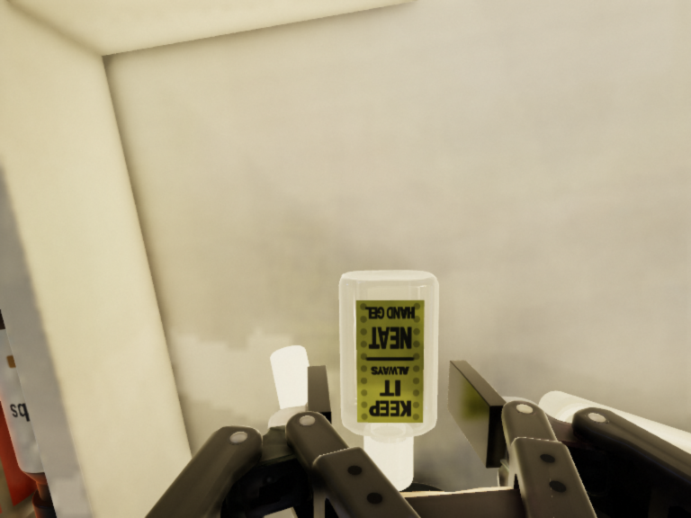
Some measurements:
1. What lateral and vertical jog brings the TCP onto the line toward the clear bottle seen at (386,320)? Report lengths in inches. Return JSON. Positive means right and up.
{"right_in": 0.0, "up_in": 1.0}
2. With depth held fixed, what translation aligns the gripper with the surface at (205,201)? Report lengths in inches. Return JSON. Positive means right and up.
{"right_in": -3.1, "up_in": 2.8}
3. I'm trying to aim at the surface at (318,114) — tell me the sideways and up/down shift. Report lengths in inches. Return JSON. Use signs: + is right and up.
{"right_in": -1.0, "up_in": 4.4}
